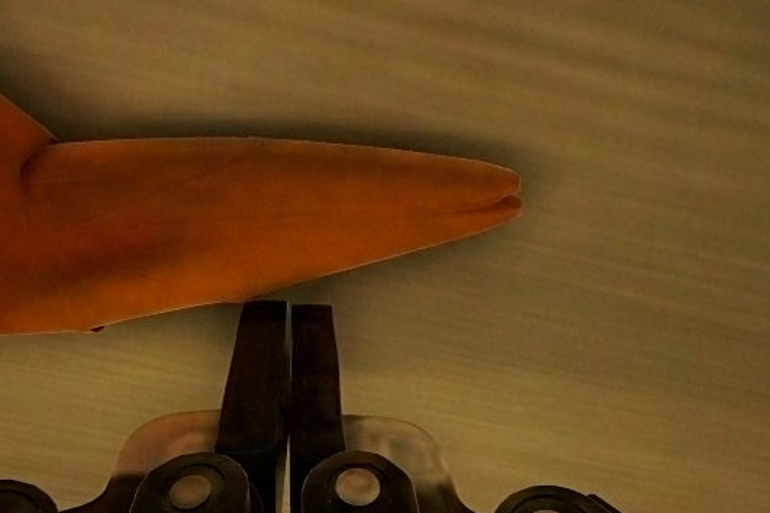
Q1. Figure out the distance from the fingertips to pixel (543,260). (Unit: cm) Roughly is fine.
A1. About 5 centimetres.

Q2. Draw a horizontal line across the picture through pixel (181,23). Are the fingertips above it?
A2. No.

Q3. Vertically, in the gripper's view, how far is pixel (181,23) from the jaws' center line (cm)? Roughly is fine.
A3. 5 centimetres up.

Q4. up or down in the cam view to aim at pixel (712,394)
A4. Down.

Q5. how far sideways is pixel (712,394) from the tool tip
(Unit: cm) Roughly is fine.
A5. 8 centimetres right.

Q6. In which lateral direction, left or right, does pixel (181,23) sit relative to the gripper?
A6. Left.

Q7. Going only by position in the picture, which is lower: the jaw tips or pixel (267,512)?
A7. Pixel (267,512).

